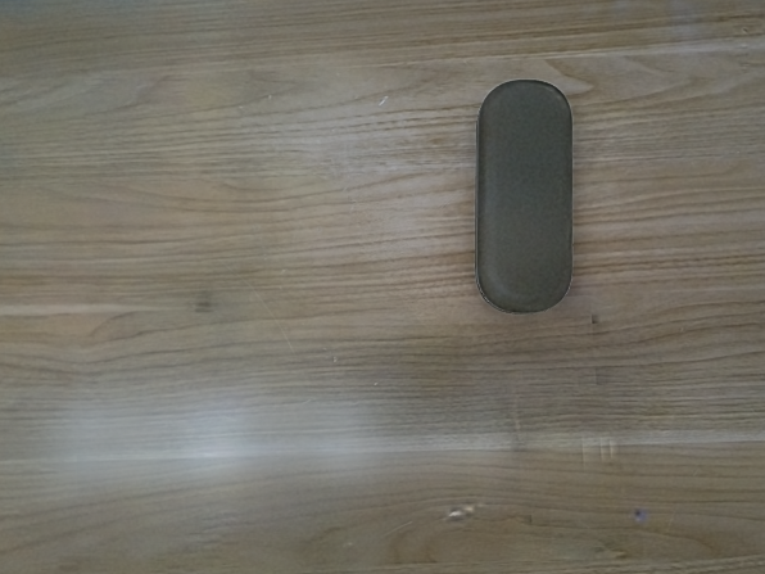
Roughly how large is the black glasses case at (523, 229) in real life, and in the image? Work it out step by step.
Physical span ≈ 15.7 cm
Edges: (523, 79), (523, 314)
Span in pixels = 314 − 79 = 235 px
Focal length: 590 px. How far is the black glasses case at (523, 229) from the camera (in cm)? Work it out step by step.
Distance = focal length × physical span / span in pixels = 590 × 15.7 / 235 = 39.4 cm
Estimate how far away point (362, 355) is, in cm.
42.1
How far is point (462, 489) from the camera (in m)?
0.414
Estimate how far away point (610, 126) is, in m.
0.427
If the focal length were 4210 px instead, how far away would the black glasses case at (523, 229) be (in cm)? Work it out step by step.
Distance = focal length × physical span / span in pixels = 4210 × 15.7 / 235 = 281.3 cm
